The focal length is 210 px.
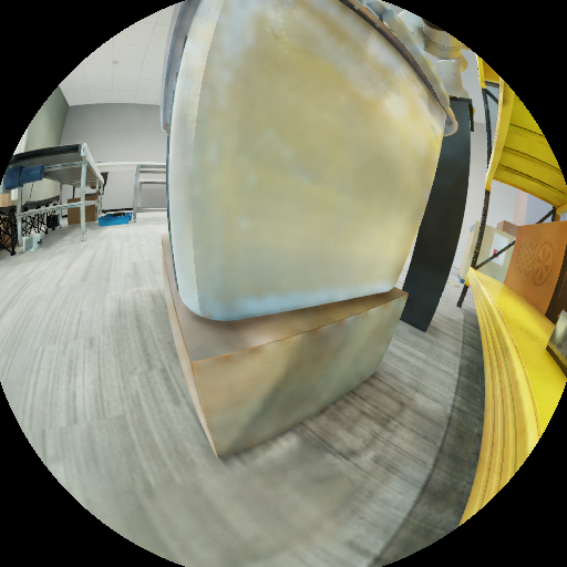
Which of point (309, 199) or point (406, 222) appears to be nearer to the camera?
point (309, 199)

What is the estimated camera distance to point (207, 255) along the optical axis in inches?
5.49

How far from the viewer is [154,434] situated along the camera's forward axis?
0.195 meters

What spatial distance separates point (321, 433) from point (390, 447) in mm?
118

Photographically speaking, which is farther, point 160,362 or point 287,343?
point 160,362

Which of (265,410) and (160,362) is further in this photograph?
(160,362)

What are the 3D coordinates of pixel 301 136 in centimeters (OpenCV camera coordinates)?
(1.3, -10.6, 12.3)

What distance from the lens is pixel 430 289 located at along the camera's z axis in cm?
54.8

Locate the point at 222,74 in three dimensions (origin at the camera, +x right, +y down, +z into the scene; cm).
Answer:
(-3.8, -12.9, 7.7)

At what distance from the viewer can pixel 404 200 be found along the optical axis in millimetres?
224

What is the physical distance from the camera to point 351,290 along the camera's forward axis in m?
0.247

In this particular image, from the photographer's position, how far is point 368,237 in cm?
21.6

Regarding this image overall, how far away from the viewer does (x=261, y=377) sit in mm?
173

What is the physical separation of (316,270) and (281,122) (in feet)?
0.438

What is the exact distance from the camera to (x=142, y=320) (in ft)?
1.411

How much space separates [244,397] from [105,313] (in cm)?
50.4

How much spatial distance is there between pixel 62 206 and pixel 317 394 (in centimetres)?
188.0

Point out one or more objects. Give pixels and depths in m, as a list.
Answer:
- carton [289, 354]: 0.183 m
- plastic bin [299, 194]: 0.147 m
- conveyor [84, 163]: 0.812 m
